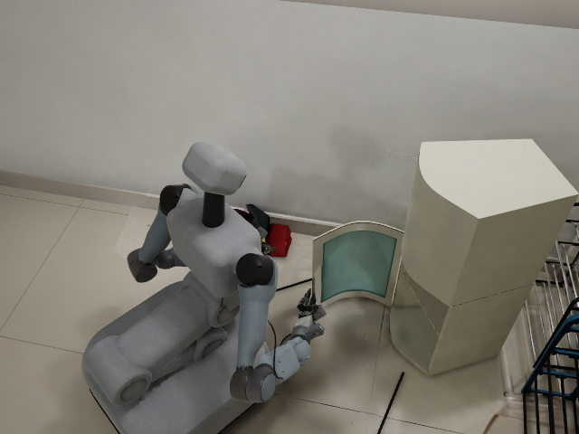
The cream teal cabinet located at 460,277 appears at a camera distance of 1.8 meters.
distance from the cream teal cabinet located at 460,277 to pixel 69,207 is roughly 2.1 meters
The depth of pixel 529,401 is 2.3 meters.
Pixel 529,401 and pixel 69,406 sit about 1.8 meters from each other.
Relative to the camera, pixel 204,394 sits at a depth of 2.0 meters.
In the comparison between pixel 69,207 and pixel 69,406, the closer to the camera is pixel 69,406.
